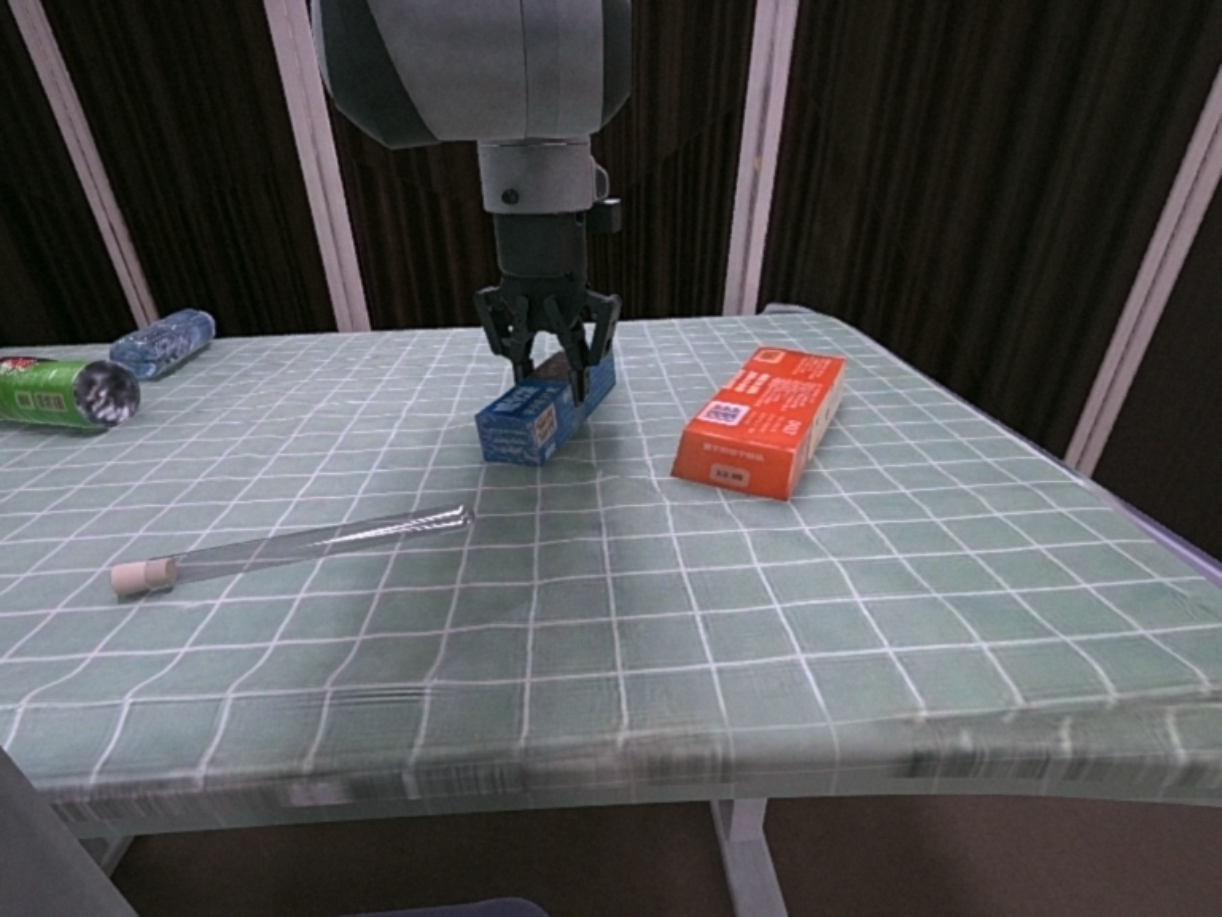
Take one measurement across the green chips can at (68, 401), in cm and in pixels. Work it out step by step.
Physical span: about 6.0 cm
Edges: (68, 424), (70, 361)
Apparent span = sqrt((70 - 68)^2 + (424 - 361)^2) = 63 px
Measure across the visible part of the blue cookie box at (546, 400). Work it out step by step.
Physical span: about 6.9 cm
Edges: (528, 377), (572, 433)
Apparent span = sqrt((572 - 528)^2 + (433 - 377)^2) = 71 px
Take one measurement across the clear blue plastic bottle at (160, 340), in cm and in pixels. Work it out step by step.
Physical span: about 6.1 cm
Edges: (152, 323), (173, 365)
Apparent span = sqrt((173 - 152)^2 + (365 - 323)^2) = 47 px
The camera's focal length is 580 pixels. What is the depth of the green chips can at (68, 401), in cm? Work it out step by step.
Distance = focal length * physical span / apparent span = 580 * 6.0 / 63 = 55.2 cm
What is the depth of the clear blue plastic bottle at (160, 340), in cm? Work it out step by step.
Distance = focal length * physical span / apparent span = 580 * 6.1 / 47 = 75.3 cm
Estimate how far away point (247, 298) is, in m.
1.072
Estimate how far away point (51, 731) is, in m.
0.270
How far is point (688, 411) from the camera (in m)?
0.583
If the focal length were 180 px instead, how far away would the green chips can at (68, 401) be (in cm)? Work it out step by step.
Distance = focal length * physical span / apparent span = 180 * 6.0 / 63 = 17.1 cm
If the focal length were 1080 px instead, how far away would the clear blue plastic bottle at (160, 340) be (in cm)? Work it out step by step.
Distance = focal length * physical span / apparent span = 1080 * 6.1 / 47 = 140.2 cm
